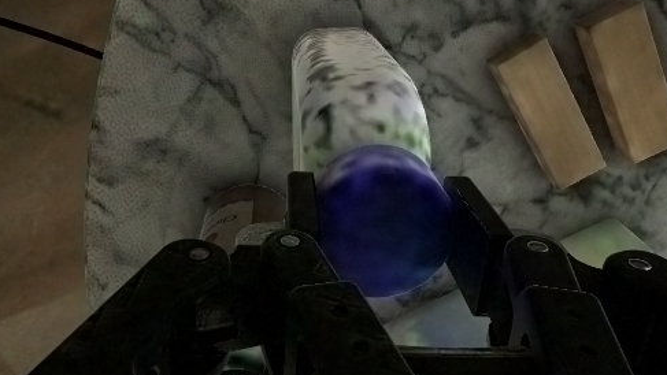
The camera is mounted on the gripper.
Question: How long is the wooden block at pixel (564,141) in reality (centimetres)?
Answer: about 7.6 cm

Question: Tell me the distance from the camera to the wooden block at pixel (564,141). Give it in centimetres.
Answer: about 28.5 cm

